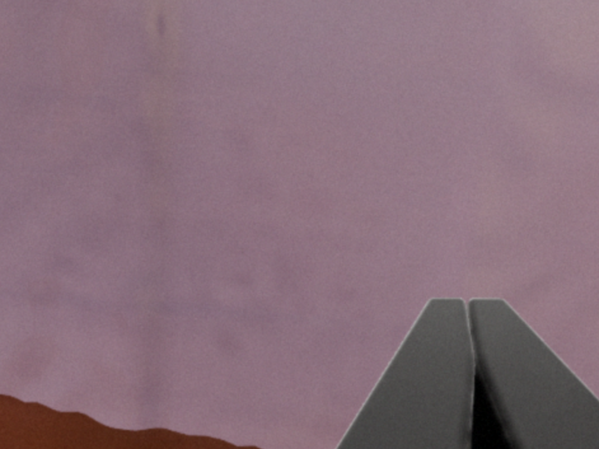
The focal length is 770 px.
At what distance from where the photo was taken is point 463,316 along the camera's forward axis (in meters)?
0.080

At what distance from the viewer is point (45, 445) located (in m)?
0.181

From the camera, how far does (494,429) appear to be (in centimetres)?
6.7

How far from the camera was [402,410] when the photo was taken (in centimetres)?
6.5

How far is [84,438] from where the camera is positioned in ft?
0.587

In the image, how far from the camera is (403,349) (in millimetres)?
75
